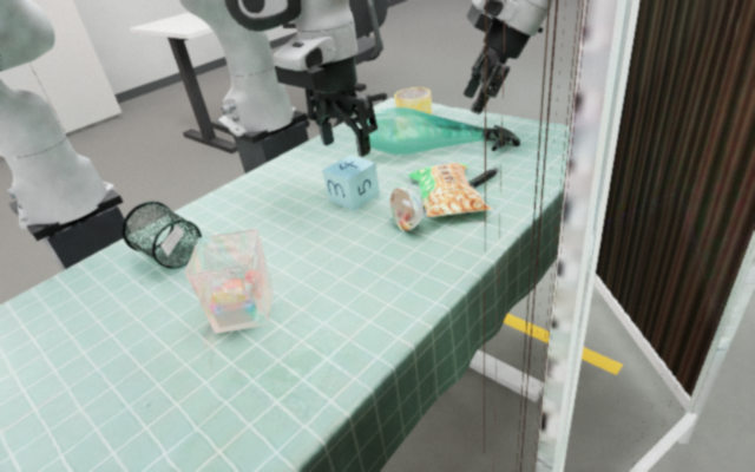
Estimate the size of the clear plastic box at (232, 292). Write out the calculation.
Real span ≈ 13.3 cm
Edge pixels: (216, 234), (243, 329)
Span in pixels = √((243 - 216)² + (329 - 234)²) = 99 px
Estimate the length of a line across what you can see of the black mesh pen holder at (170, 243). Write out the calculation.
Real span ≈ 7.9 cm
Edge pixels: (147, 256), (172, 212)
Span in pixels = √((172 - 147)² + (256 - 212)²) = 51 px
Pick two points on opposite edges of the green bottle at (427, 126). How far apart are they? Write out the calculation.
Real span ≈ 7.5 cm
Edge pixels: (427, 113), (427, 150)
Span in pixels = 150 - 113 = 37 px
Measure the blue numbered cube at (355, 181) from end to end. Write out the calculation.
Real span ≈ 9.7 cm
Edge pixels: (325, 188), (377, 177)
Span in pixels = √((377 - 325)² + (188 - 177)²) = 53 px
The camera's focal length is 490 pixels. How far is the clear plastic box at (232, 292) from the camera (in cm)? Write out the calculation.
Distance = focal length · real span / span in pixels = 490 · 13.3 / 99 = 65.8 cm
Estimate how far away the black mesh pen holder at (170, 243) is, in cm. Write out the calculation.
Distance = focal length · real span / span in pixels = 490 · 7.9 / 51 = 75.9 cm
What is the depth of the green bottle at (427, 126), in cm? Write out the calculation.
Distance = focal length · real span / span in pixels = 490 · 7.5 / 37 = 99.3 cm
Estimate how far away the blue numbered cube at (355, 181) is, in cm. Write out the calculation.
Distance = focal length · real span / span in pixels = 490 · 9.7 / 53 = 89.7 cm
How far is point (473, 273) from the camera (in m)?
0.697
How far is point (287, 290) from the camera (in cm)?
71.7
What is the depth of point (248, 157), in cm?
130.2
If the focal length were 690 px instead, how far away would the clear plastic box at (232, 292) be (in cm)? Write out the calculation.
Distance = focal length · real span / span in pixels = 690 · 13.3 / 99 = 92.7 cm
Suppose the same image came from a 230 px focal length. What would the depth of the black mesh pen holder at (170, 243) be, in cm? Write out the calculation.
Distance = focal length · real span / span in pixels = 230 · 7.9 / 51 = 35.6 cm
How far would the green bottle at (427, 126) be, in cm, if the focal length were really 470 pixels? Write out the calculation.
Distance = focal length · real span / span in pixels = 470 · 7.5 / 37 = 95.3 cm
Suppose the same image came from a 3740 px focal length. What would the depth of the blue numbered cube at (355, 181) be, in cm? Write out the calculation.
Distance = focal length · real span / span in pixels = 3740 · 9.7 / 53 = 684.5 cm
